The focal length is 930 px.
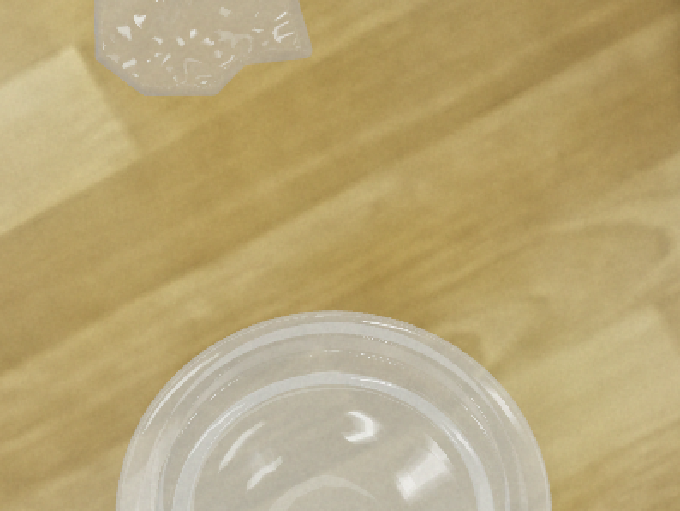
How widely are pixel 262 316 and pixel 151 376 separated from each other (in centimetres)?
2.8

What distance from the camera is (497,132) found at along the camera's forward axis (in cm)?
19.6

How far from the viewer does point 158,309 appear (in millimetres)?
205

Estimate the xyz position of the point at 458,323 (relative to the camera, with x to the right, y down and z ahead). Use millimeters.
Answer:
(26, 15, 205)

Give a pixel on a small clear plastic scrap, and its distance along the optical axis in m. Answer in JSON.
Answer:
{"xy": [146, 24], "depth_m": 0.189}

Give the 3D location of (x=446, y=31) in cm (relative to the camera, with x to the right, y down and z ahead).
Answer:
(2.2, -4.7, 19.1)

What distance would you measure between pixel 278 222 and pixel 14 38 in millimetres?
67

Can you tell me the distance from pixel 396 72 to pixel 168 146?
5.1 cm

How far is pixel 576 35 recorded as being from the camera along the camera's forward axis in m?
0.191

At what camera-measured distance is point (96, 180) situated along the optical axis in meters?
0.199

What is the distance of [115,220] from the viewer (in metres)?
0.201

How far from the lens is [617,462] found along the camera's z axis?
21.1cm

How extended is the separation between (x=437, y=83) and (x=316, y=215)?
38 millimetres

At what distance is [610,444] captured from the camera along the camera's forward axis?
210 millimetres

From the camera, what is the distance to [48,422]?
21.1 centimetres
